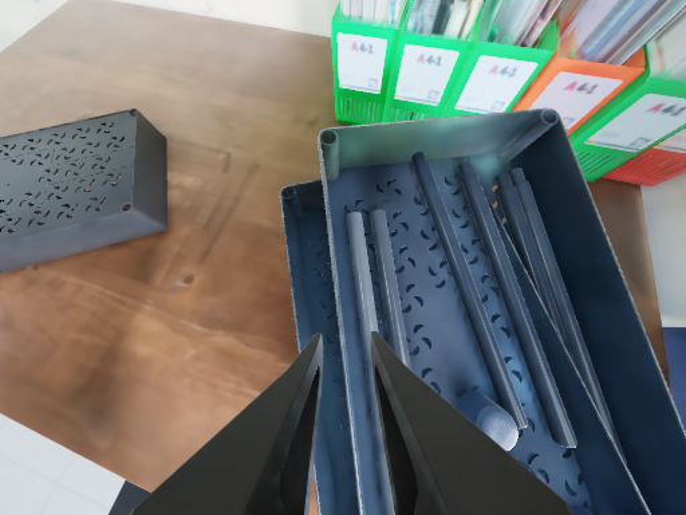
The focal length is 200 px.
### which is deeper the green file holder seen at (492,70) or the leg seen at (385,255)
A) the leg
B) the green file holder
B

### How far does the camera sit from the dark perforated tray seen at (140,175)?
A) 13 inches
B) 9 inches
A

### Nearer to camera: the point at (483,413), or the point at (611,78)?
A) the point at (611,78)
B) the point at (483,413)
B

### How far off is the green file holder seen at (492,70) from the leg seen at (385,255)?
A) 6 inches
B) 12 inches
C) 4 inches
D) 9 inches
B

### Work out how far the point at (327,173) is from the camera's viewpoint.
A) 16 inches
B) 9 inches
B

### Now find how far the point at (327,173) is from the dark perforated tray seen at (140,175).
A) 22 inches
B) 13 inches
B

